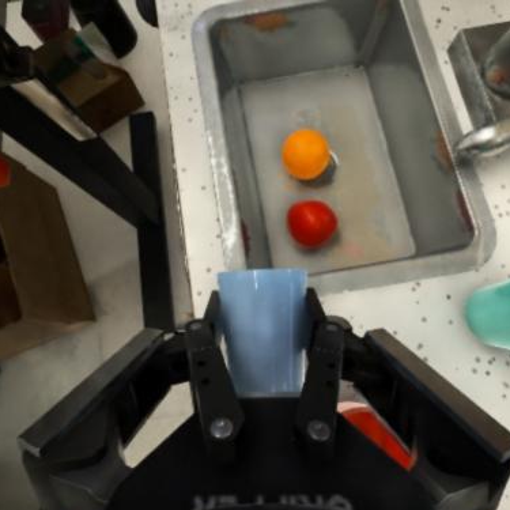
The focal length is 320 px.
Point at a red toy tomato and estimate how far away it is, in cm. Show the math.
Position in the image: (310, 225)
Edge pixels: (287, 223), (338, 223)
Size in the image = 338 − 287 = 51 px
Real size ≈ 4.3 cm
Depth = focal length × real size ÷ size in the image = 320 × 4.3 ÷ 51 = 27.0 cm
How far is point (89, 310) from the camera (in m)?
0.760
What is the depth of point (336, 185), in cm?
29.8
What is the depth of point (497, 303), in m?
0.174
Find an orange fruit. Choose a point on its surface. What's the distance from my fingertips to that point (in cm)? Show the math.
Where the fingertips would meet: at (261, 306), depth ≈ 18.2 cm
Orange fruit: at (312, 162), depth ≈ 26.8 cm
Forward = object depth − fingertip depth = 26.8 − 18.2 = 8.6 cm
Right of the fingertips ≈ 4.4 cm
Down from the fingertips ≈ -11.0 cm
Distance = √(forward² + right² + down²) = √(8.6² + 4.4² + (-11.0)²) = 14.6 cm
